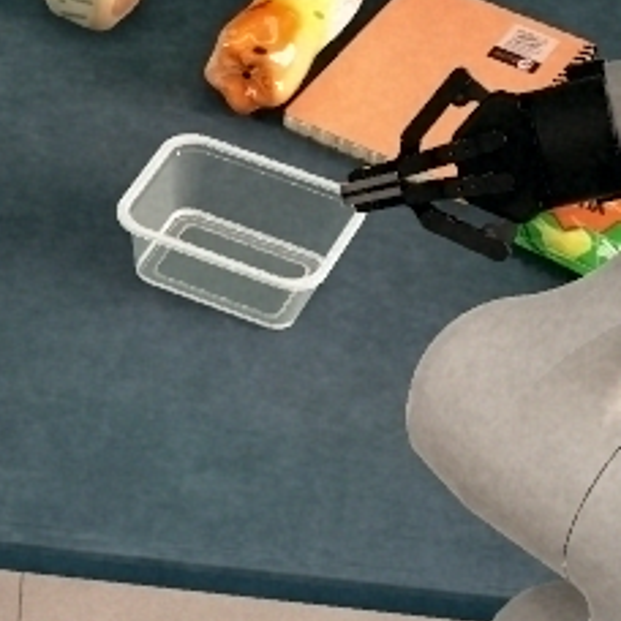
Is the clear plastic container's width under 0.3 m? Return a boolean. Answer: true
